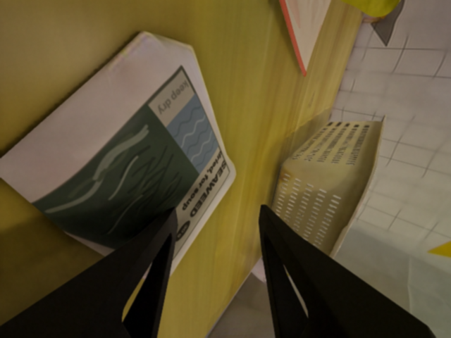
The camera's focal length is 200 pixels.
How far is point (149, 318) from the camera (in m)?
0.084
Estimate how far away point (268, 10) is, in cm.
13.8
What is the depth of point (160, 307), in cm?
9.0
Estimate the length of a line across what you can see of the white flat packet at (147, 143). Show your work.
Physical span: about 8.8 cm
Edges: (69, 235), (203, 80)
Span in the image = sqrt((203 - 69)^2 + (235 - 80)^2) = 205 px
